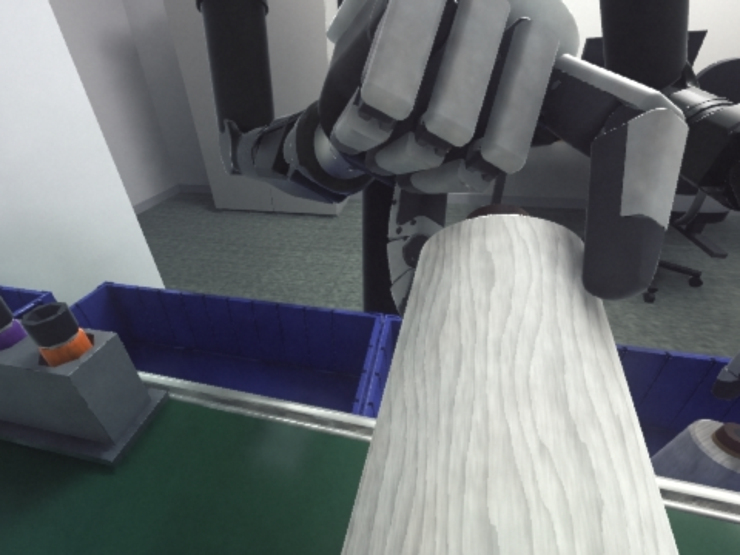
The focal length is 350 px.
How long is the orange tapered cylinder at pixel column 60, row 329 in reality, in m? 0.043 meters
